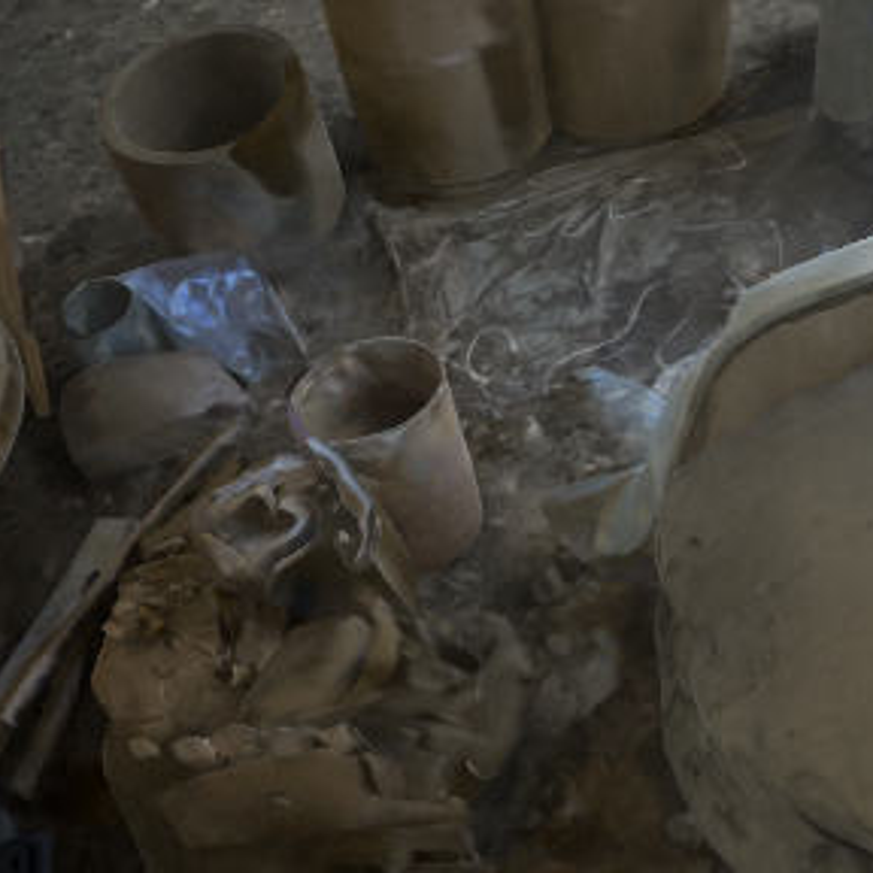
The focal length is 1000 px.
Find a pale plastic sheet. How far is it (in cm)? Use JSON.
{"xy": [586, 516], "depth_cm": 94.5}
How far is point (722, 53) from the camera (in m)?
1.344
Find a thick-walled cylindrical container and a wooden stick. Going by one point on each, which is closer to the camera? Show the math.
Thick-walled cylindrical container: pixel (210, 143), depth ≈ 139.9 cm
Wooden stick: pixel (25, 771), depth ≈ 93.4 cm
Depths: 93.4 < 139.9
Closer: wooden stick
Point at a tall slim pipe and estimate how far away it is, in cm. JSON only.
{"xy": [847, 95], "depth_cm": 128.4}
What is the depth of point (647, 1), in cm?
121.3
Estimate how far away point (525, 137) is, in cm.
135.0
